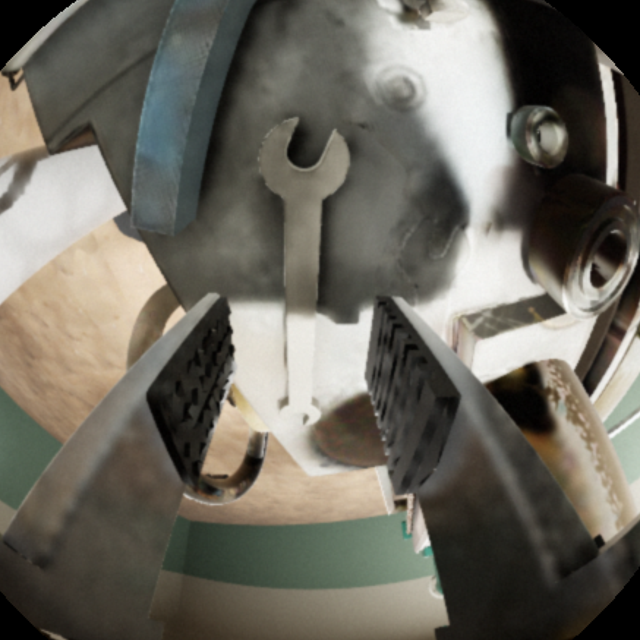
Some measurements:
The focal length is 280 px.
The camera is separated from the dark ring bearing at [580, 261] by 5.9 cm.
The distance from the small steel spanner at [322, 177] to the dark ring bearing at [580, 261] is 8.2 cm.
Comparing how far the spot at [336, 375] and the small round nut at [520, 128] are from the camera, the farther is the spot at [336, 375].
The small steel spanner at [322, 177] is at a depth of 6.2 cm.
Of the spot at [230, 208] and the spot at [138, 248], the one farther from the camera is the spot at [138, 248].
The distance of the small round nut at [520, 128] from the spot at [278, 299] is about 9.2 cm.
